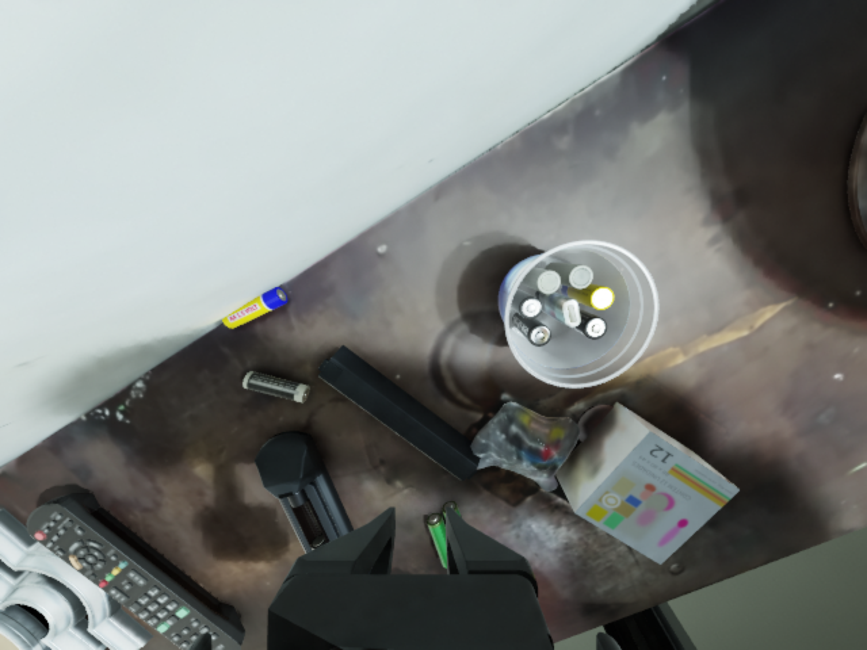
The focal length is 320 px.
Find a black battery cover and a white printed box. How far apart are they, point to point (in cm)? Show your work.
Black battery cover: at (401, 406), depth ~ 25.3 cm
White printed box: at (606, 466), depth ~ 23.0 cm
Offset in the image plane ~ 15.6 cm
Depth offset = 25.3 - 23.0 = 2.3 cm
Straight-line distance = sqrt(offset in the image plane**2 + depth offset**2) = sqrt(15.6**2 + 2.3**2) = 15.8 cm
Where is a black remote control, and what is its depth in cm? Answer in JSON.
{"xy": [180, 619], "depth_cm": 29.1}
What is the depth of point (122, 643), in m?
0.32
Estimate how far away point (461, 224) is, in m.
0.23
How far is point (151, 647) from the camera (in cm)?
34.1
